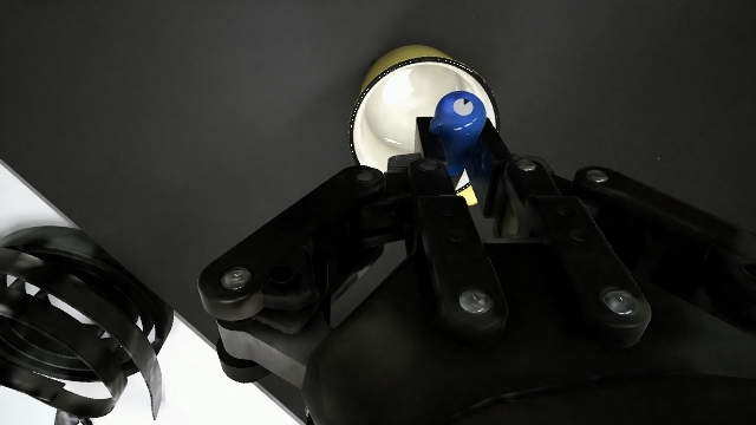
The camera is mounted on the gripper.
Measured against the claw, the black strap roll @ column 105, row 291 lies left.
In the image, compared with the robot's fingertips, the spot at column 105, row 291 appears lower.
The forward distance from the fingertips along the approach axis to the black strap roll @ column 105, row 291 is 0.164 meters.
